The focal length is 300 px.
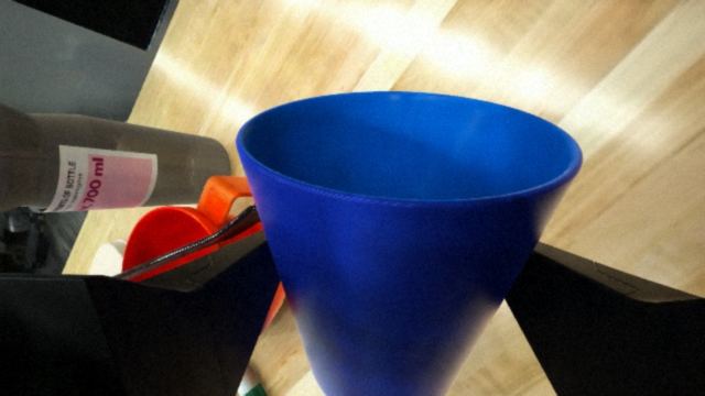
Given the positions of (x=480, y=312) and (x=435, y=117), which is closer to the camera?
(x=480, y=312)

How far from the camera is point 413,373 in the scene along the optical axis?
77 millimetres

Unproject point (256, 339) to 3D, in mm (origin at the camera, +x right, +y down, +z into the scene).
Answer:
(-28, 41, 85)

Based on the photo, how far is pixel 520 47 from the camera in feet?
0.621

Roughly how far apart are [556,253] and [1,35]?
165.5cm

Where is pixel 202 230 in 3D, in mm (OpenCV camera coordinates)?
(-149, 32, 293)

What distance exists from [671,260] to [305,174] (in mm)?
202

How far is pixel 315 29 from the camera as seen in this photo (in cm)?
25.7

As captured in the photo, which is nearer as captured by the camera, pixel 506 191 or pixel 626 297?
pixel 626 297

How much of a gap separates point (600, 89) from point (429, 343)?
190 mm

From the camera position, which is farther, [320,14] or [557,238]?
[320,14]

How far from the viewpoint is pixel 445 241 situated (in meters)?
0.048

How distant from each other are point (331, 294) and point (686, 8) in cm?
23.5

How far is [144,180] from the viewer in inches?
9.03

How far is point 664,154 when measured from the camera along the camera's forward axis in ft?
0.527

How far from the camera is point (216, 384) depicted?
6.7 centimetres

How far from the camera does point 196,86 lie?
32.8 centimetres
